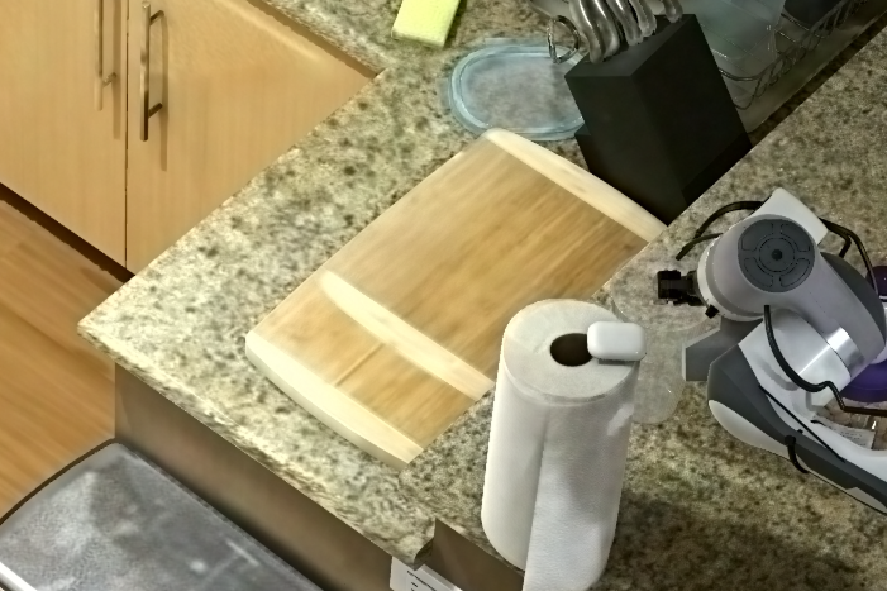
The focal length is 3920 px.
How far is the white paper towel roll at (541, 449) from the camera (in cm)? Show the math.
Real span: about 14.2 cm
Edge pixels: (488, 442), (626, 460)
Apparent span = sqrt((626 - 488)^2 + (460 - 442)^2) = 139 px
Distance from the camera = focal length * real span / apparent span = 3920 * 14.2 / 139 = 400.5 cm
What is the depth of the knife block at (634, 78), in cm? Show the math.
Real span: about 16.7 cm
Edge pixels: (577, 104), (709, 46)
Apparent span = sqrt((709 - 577)^2 + (104 - 46)^2) = 144 px
Distance from the camera = focal length * real span / apparent span = 3920 * 16.7 / 144 = 454.6 cm
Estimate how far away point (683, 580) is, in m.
4.091
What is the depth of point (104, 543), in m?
4.501
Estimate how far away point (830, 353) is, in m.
3.589
